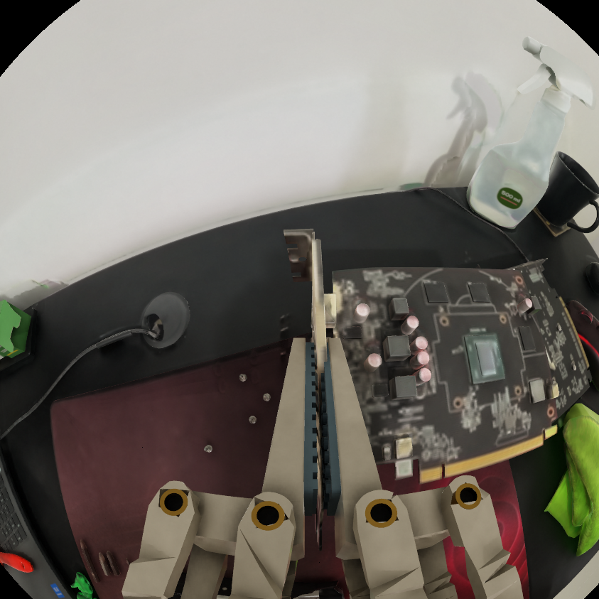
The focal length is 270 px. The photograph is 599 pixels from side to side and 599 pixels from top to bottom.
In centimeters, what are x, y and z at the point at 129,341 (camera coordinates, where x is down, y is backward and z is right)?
(3.9, -23.1, -17.0)

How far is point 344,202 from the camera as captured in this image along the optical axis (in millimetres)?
301

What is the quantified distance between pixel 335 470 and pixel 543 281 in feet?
0.996

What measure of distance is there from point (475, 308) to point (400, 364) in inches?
2.32

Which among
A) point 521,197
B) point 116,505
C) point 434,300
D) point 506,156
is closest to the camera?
point 434,300

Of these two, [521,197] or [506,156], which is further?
[521,197]

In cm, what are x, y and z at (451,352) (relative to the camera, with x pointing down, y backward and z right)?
(2.6, -12.0, 7.7)

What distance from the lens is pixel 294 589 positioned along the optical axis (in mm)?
116

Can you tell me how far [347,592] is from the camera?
0.395 feet

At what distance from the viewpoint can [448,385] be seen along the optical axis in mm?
112

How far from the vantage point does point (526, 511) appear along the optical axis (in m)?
0.133

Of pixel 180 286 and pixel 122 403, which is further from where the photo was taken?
pixel 180 286

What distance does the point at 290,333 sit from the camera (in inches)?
9.04

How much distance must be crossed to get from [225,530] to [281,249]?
253 millimetres

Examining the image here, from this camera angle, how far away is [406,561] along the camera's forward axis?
26mm

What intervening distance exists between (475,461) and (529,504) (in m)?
0.185

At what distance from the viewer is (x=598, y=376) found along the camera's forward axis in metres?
0.168
